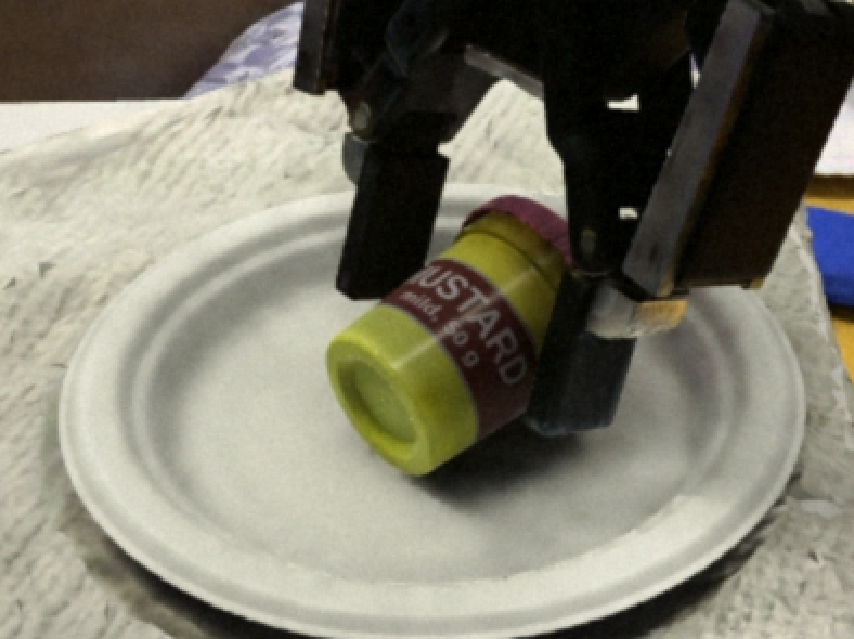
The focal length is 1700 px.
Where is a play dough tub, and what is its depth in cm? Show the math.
Location: (449, 393)
Edges: (358, 433), (565, 261)
Span in pixels = √((565 − 358)² + (433 − 261)²) = 269 px
Physical span ≈ 6.3 cm
Depth = focal length × physical span ÷ span in pixels = 1700 × 6.3 ÷ 269 = 39.8 cm
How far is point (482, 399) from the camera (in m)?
0.378
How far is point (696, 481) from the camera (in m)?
0.375
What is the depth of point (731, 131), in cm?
31.7
